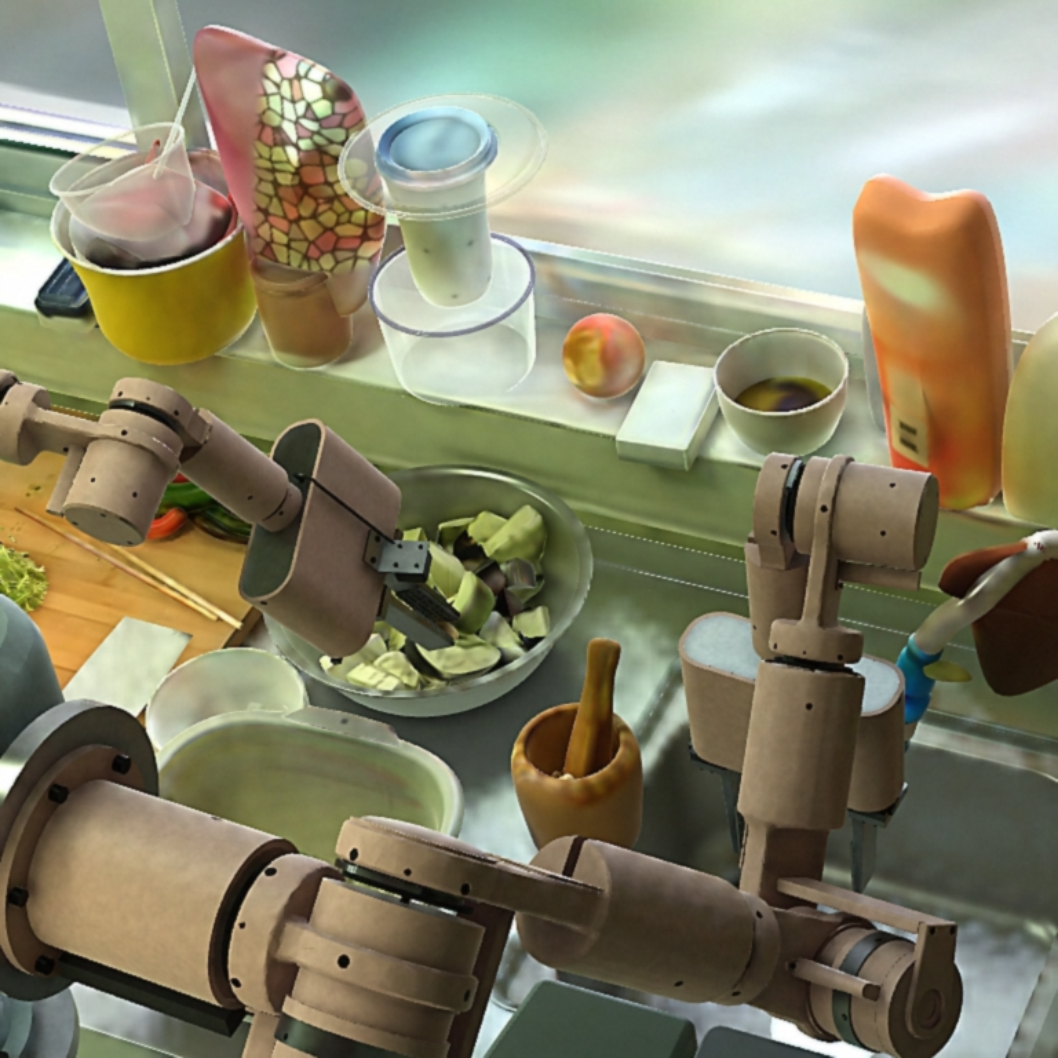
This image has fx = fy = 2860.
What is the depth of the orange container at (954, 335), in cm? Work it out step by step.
Actual size ≈ 10.1 cm
Edge pixels: (874, 349), (1011, 326)
Size in the image = sqrt((1011 - 874)^2 + (349 - 326)^2) = 139 px
Depth = focal length * actual size / size in the image = 2860 * 10.1 / 139 = 207.8 cm
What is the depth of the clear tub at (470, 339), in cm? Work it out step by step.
Actual size ≈ 12.5 cm
Edge pixels: (383, 333), (534, 309)
Size in the image = sqrt((534 - 383)^2 + (333 - 309)^2) = 153 px
Depth = focal length * actual size / size in the image = 2860 * 12.5 / 153 = 233.7 cm
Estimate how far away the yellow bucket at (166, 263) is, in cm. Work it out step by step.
Actual size ≈ 20.5 cm
Edge pixels: (117, 135), (188, 362)
Size in the image = sqrt((188 - 117)^2 + (362 - 135)^2) = 238 px
Depth = focal length * actual size / size in the image = 2860 * 20.5 / 238 = 246.3 cm
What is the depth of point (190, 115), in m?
2.44
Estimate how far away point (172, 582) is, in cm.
238.9
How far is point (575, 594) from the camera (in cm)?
225.5
